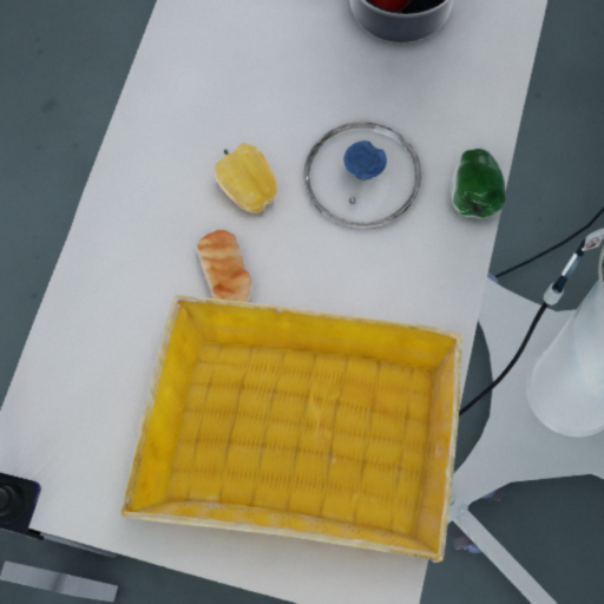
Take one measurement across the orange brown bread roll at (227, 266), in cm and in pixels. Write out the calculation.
Actual span ≈ 5.7 cm
Edges: (205, 275), (243, 261)
Apparent span = √((243 - 205)² + (275 - 261)²) = 40 px
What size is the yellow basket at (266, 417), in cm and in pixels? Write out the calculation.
Actual span ≈ 39.4 cm
Edges: (145, 402), (455, 447)
Apparent span = √((455 - 145)² + (447 - 402)²) = 313 px
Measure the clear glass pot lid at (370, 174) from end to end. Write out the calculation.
Actual span ≈ 17.0 cm
Edges: (304, 174), (421, 174)
Apparent span = 421 - 304 = 117 px
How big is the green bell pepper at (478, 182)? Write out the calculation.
Actual span ≈ 10.1 cm
Edges: (478, 148), (478, 218)
Apparent span = 218 - 148 = 70 px
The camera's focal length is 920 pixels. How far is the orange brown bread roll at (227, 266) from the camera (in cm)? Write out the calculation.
Distance from the camera = focal length × actual span / apparent span = 920 × 5.7 / 40 = 131.1 cm
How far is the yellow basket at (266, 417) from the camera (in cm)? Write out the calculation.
Distance from the camera = focal length × actual span / apparent span = 920 × 39.4 / 313 = 115.8 cm
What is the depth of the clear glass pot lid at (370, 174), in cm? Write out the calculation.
Distance from the camera = focal length × actual span / apparent span = 920 × 17.0 / 117 = 133.7 cm
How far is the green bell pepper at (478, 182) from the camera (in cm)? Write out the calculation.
Distance from the camera = focal length × actual span / apparent span = 920 × 10.1 / 70 = 132.7 cm
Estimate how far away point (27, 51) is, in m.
2.332
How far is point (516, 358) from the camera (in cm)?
172.4
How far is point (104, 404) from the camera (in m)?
1.240
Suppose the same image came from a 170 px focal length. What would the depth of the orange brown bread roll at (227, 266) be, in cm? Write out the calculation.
Distance from the camera = focal length × actual span / apparent span = 170 × 5.7 / 40 = 24.2 cm
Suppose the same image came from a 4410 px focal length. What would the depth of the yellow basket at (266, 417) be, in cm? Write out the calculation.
Distance from the camera = focal length × actual span / apparent span = 4410 × 39.4 / 313 = 555.1 cm
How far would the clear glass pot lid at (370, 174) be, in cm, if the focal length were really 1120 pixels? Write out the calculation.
Distance from the camera = focal length × actual span / apparent span = 1120 × 17.0 / 117 = 162.7 cm
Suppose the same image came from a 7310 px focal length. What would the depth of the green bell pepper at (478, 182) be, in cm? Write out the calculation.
Distance from the camera = focal length × actual span / apparent span = 7310 × 10.1 / 70 = 1054.7 cm
